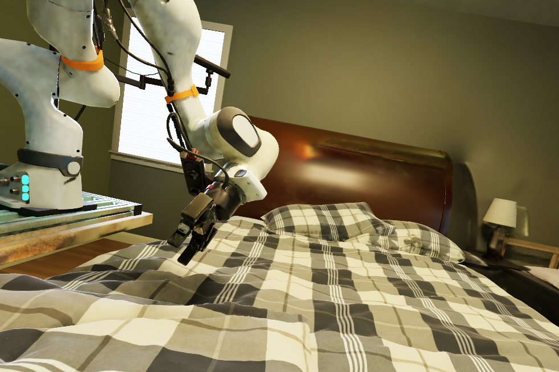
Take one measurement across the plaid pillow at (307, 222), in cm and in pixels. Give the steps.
Real size ≈ 64.9 cm
Edges: (267, 224), (381, 220)
Size in the image = √((381 - 267)² + (224 - 220)²) = 114 px
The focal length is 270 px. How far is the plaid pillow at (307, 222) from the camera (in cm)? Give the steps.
Distance from the camera = focal length · real size / size in the image = 270 · 64.9 / 114 = 153.7 cm
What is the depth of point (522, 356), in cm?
66.6
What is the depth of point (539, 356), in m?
0.672
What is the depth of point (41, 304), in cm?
41.8
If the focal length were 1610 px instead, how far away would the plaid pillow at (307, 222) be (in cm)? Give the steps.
Distance from the camera = focal length · real size / size in the image = 1610 · 64.9 / 114 = 916.6 cm
